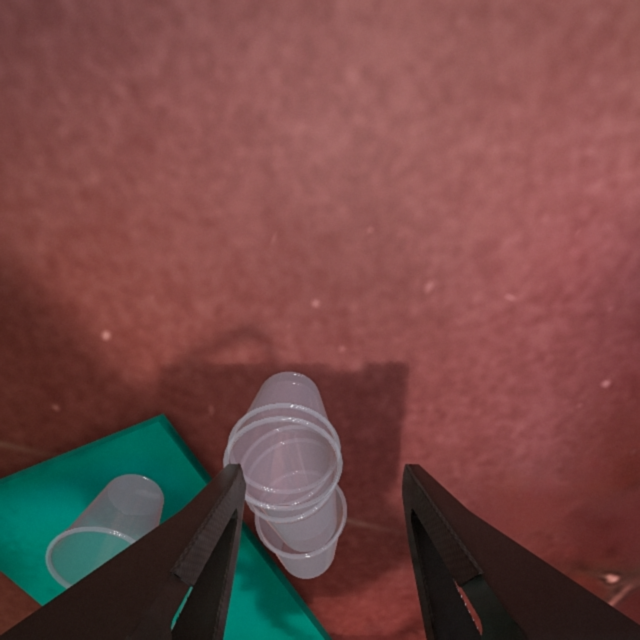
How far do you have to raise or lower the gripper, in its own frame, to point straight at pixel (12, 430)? 0.5 in down
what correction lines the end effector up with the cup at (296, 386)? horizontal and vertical 0.4 in left; 0.8 in up
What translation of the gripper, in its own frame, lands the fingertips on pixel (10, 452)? 5.8 in left; 1.0 in down; 1.7 in forward
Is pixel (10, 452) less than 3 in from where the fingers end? Nope
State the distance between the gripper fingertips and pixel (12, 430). Around 5.9 in
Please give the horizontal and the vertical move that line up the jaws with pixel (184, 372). 2.4 in left; 0.7 in up
